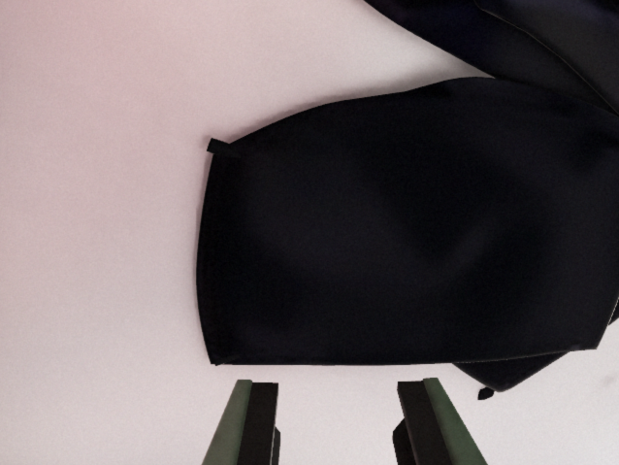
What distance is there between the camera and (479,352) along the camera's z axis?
257 millimetres

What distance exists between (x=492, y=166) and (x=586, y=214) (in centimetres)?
6.2

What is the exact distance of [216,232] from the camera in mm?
219

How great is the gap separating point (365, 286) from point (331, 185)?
5.2 cm

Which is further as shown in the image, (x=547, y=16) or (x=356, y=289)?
(x=356, y=289)

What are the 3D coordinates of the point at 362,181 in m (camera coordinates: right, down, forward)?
(0.023, -0.022, 0.220)

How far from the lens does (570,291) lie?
24.7cm

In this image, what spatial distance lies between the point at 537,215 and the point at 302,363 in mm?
138

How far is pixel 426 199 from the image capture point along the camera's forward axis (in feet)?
0.731

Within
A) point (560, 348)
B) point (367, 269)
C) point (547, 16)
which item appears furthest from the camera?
point (560, 348)

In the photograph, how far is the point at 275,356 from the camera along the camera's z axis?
247 millimetres

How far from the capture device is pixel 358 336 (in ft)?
0.815

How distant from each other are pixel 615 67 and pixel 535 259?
0.103m

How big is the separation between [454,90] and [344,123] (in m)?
0.049

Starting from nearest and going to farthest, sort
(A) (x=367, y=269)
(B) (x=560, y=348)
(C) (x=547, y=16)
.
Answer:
(C) (x=547, y=16), (A) (x=367, y=269), (B) (x=560, y=348)

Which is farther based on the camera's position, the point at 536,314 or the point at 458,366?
the point at 458,366

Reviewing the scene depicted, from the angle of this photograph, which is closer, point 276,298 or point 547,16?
point 547,16

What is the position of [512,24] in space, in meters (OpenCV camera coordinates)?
(0.087, -0.089, 0.196)

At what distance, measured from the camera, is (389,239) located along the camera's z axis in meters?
0.230

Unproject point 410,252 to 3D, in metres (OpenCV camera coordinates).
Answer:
(0.047, 0.009, 0.232)

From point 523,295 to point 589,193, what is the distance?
62mm

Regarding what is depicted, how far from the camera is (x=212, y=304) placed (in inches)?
9.10

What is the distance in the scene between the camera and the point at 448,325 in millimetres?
248
